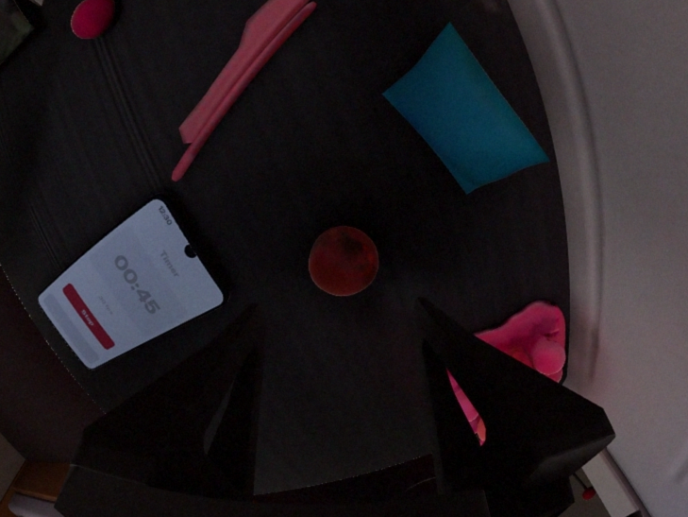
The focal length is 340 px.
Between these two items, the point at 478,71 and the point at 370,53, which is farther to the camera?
the point at 370,53

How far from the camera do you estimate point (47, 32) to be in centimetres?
10.9

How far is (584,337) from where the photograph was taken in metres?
0.184

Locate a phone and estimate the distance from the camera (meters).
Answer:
(101, 285), 0.163 meters

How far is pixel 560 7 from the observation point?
9.5 centimetres

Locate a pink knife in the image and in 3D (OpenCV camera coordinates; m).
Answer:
(262, 29), at (-0.037, -0.104, 0.125)

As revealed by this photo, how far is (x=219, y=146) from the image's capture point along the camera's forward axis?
148mm

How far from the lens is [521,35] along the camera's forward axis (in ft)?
0.431

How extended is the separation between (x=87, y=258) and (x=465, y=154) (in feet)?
0.676

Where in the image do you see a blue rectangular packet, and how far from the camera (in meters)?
[449,123], 0.121 meters

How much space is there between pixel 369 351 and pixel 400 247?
6.8 centimetres

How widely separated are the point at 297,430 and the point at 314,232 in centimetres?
15.1

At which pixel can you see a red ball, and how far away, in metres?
(338, 252), 0.144 metres

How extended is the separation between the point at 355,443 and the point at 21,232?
29.1 centimetres

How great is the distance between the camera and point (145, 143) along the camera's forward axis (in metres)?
0.144

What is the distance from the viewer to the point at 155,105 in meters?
0.137

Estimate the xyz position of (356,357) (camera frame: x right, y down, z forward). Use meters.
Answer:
(0.008, 0.060, 0.198)

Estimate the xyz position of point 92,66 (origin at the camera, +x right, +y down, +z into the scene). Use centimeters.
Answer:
(-13.5, -10.4, 12.4)

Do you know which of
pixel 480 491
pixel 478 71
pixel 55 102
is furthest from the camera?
pixel 55 102

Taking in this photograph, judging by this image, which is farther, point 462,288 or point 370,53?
point 462,288

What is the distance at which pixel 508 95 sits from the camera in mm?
144
